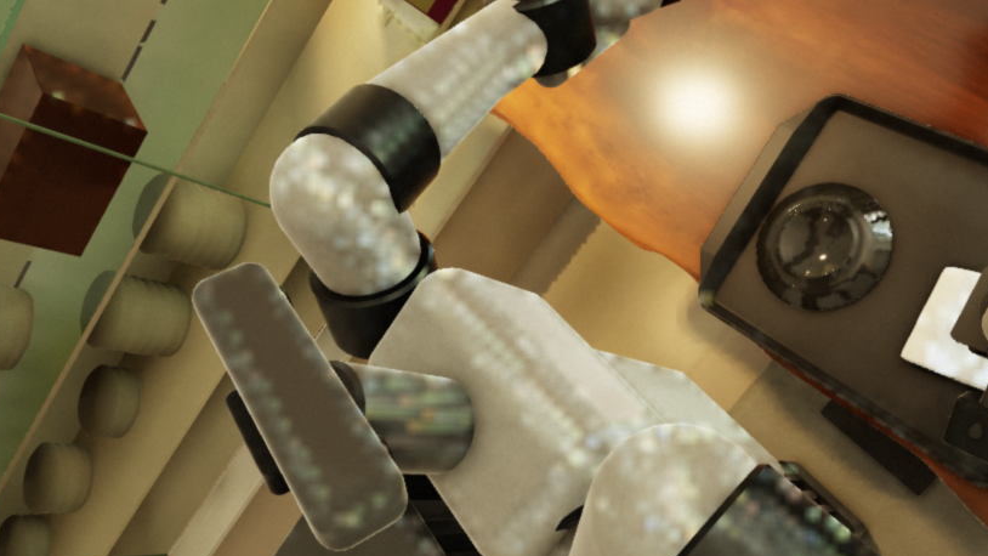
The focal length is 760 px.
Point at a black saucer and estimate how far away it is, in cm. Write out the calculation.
Pixel: (805, 262)
Opposite edges: (756, 245), (891, 245)
Size in the image = 891 - 756 = 135 px
True size ≈ 15.1 cm
Distance = focal length · true size / size in the image = 760 · 15.1 / 135 = 85.0 cm
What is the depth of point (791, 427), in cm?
134.8
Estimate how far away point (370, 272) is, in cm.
52.6
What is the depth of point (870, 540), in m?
1.239
